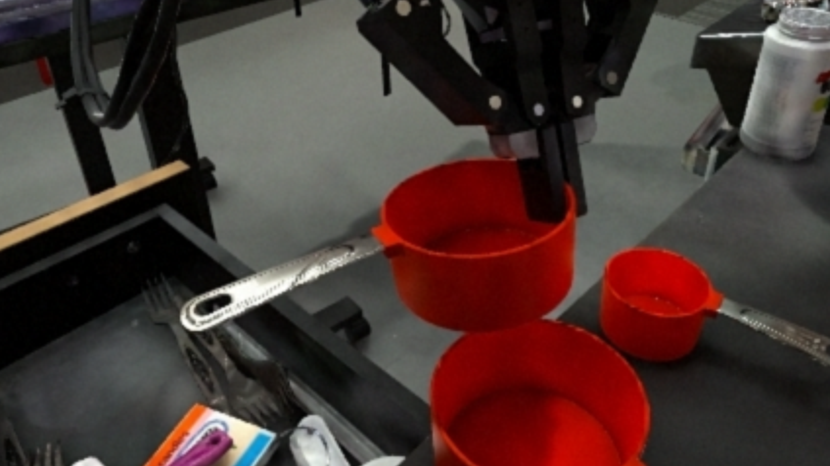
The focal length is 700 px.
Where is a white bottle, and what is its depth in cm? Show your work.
Position in the image: (811, 77)
Edges: (768, 156), (816, 8)
Size in pixels = sqrt((816 - 768)**2 + (156 - 8)**2) = 156 px
Real size ~ 10.9 cm
Distance = focal length * real size / size in pixels = 700 * 10.9 / 156 = 48.9 cm
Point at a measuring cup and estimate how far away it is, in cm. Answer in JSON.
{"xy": [543, 414], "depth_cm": 33.2}
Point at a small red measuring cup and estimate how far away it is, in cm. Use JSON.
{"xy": [654, 296], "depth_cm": 39.7}
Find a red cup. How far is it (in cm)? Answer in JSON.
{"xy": [449, 249], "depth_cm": 29.8}
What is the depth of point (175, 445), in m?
0.46
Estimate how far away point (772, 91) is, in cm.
50.2
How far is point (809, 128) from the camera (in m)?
0.51
